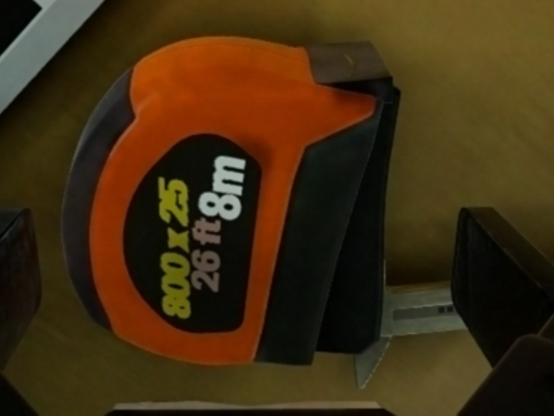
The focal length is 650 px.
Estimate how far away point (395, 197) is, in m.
0.20
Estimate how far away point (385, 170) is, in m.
0.15
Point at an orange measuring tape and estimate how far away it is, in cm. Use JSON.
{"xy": [178, 213], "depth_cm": 14.6}
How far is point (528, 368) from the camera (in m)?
0.07
